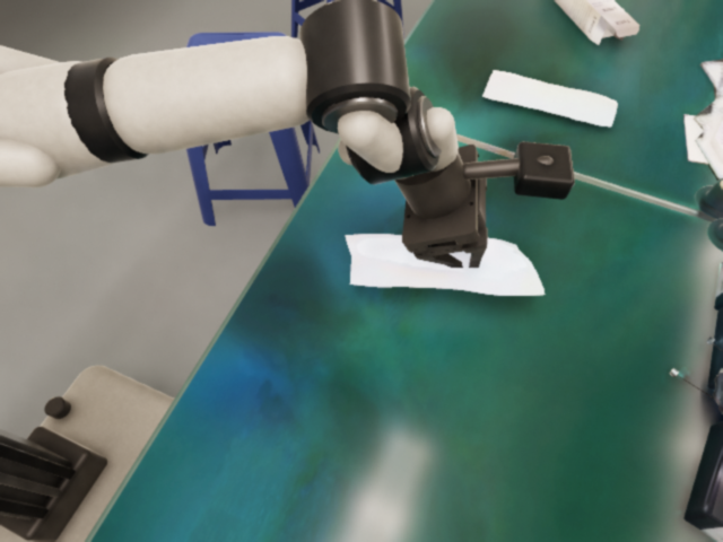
How far apart are the spot at (x=577, y=274) and the white packet seen at (x=504, y=92) in real space, point to point? I need it in meters. Round it. 0.30 m
how far apart the spot at (x=158, y=178) and the spot at (x=358, y=228)
I need it in meters. Round it. 1.27 m
The spot at (x=358, y=228) or the white packet seen at (x=504, y=92): which one is nearer the camera? The spot at (x=358, y=228)
